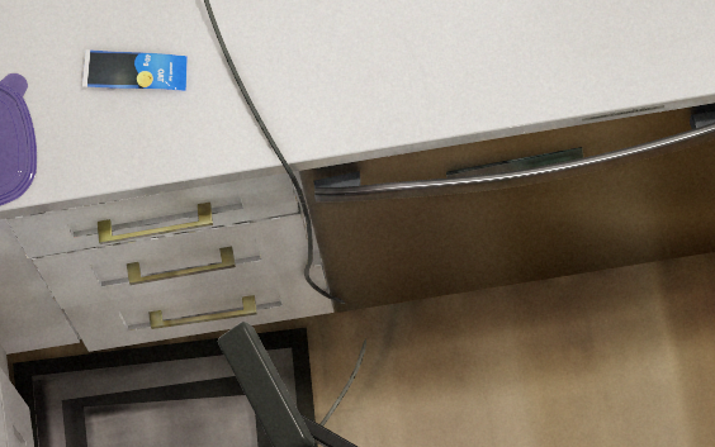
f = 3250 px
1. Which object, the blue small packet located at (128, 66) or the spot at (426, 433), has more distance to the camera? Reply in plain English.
The spot at (426, 433) is the farther one.
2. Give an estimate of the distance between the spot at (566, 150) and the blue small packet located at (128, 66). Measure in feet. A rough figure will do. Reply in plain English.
About 2 feet apart.
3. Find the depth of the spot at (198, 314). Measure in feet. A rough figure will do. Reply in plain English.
The spot at (198, 314) sits about 16 feet away.
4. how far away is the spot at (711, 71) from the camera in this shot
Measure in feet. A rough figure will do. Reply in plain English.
14 feet, roughly.
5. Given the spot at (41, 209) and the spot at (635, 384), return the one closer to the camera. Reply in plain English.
Should be the spot at (41, 209).
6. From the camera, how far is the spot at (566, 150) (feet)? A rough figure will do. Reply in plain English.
14 feet or so.
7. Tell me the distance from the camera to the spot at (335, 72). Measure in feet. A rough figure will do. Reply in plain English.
Roughly 14 feet from the viewpoint.
